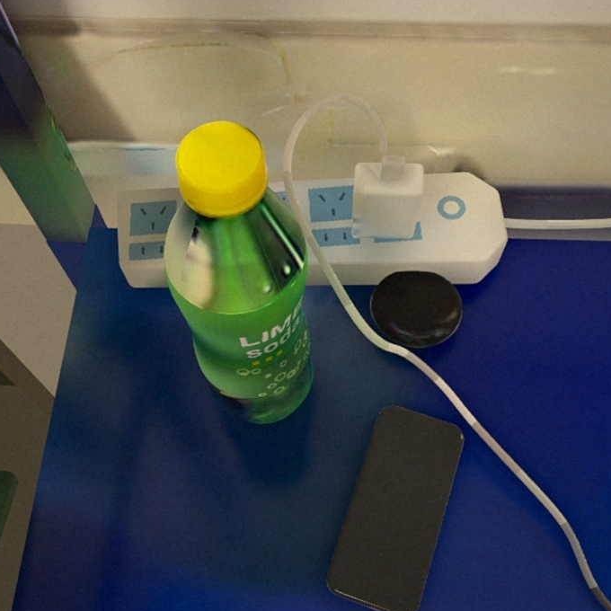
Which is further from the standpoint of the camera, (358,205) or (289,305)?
(358,205)

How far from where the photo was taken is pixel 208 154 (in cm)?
27.7

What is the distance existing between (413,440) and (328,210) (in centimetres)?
15.5

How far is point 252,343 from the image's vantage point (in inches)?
14.28

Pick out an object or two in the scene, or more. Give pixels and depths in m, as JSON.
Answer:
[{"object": "white charger plug", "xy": [394, 216], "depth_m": 0.469}, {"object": "green soda bottle", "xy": [209, 270], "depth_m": 0.311}, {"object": "black rectangular slab", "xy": [397, 470], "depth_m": 0.457}, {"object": "white charger cable", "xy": [368, 110], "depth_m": 0.417}]

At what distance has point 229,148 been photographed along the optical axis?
0.911 ft

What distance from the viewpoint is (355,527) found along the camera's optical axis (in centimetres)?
44.3

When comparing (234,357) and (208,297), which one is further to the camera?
(234,357)

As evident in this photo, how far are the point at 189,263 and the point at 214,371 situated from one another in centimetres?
10.7

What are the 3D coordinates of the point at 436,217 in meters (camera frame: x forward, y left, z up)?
(0.502, -0.083, 0.056)

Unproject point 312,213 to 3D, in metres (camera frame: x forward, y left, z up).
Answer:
(0.507, -0.004, 0.059)

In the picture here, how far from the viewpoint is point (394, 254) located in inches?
19.42

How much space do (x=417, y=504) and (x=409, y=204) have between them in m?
0.171

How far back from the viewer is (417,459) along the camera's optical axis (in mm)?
459

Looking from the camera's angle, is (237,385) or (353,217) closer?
(237,385)

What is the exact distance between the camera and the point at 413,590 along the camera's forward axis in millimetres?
429

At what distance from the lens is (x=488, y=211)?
50.2 cm

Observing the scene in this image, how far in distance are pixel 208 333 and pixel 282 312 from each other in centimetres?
3.7
